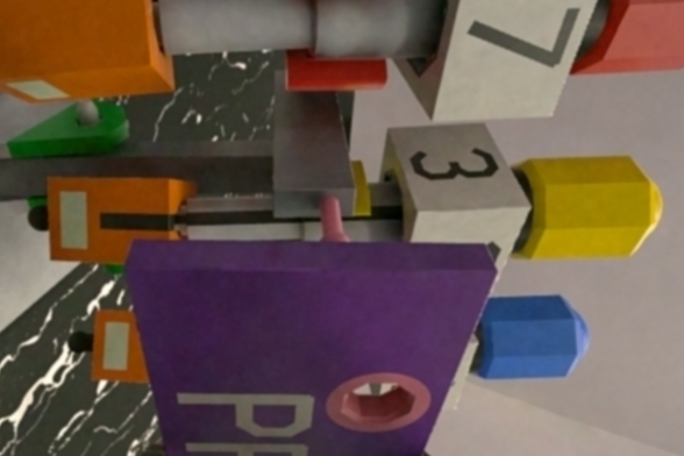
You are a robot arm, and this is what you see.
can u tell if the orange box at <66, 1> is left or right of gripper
left

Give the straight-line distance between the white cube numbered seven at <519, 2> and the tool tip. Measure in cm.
12.0 centimeters

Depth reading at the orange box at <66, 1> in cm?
13.8 centimeters

